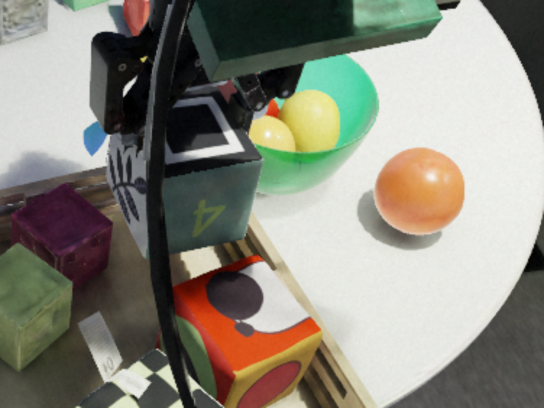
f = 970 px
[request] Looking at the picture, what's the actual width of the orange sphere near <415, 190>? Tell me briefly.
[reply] 2.8 in or so.
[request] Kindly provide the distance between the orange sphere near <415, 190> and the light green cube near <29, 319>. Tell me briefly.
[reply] Just about 12.9 in.
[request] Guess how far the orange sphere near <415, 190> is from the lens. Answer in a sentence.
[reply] That's 30.0 in.
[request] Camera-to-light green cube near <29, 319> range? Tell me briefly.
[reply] Depth: 25.4 in.
